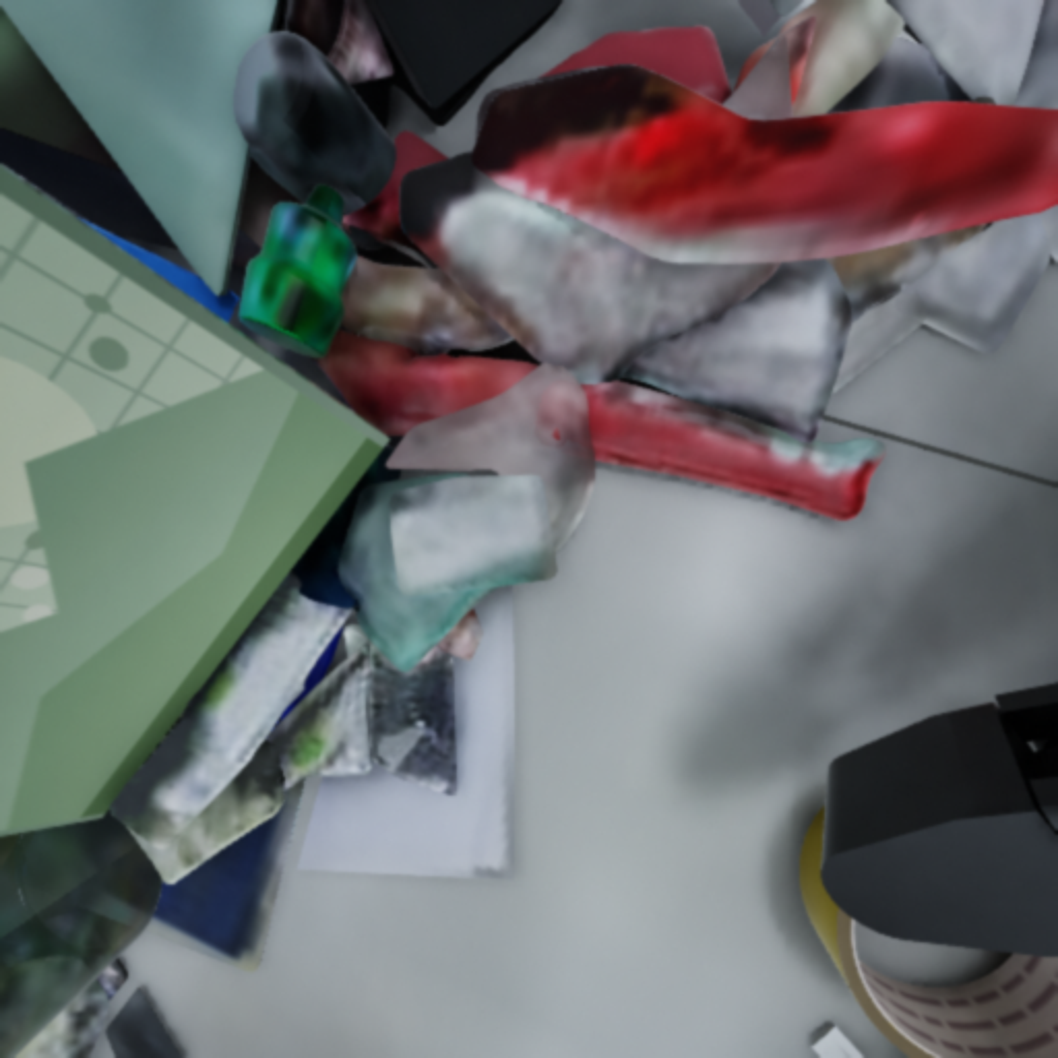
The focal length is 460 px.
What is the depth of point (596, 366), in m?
0.175
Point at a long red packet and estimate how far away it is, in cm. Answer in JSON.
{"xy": [728, 439], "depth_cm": 17.6}
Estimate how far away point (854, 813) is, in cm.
12.5
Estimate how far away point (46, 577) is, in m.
0.134
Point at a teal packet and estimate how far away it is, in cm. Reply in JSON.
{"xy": [490, 521], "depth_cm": 17.7}
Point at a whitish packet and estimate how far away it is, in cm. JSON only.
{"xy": [592, 288], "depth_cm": 15.8}
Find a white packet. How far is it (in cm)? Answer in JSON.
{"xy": [300, 639], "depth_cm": 19.6}
